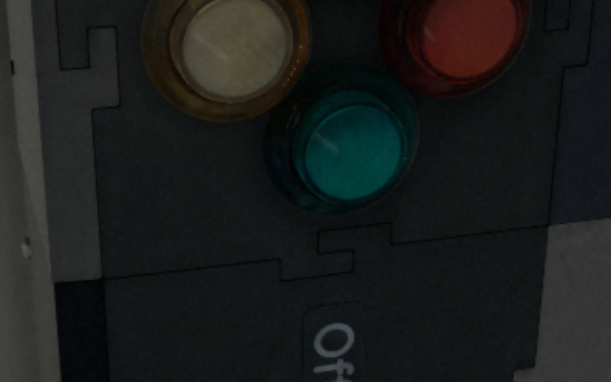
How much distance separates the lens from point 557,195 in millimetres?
293

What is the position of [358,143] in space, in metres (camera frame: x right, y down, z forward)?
(0.010, -0.010, 0.261)

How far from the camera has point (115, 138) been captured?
0.257m

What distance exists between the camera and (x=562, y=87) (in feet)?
0.926

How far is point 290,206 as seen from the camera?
0.275 metres

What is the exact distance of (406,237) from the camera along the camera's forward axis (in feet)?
0.939

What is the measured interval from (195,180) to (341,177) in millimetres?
29

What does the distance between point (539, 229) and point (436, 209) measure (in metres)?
0.026

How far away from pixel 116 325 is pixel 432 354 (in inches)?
2.92

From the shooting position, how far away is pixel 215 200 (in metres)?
0.269

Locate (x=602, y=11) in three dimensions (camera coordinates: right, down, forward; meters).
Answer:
(0.063, -0.038, 0.278)

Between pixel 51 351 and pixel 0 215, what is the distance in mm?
66

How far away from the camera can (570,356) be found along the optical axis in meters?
0.313

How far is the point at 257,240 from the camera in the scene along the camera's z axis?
276 millimetres

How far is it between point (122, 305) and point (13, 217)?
89 millimetres

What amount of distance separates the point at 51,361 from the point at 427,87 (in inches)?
4.21

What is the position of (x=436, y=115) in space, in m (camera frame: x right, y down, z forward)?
(0.028, -0.016, 0.276)

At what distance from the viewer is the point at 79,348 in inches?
10.80
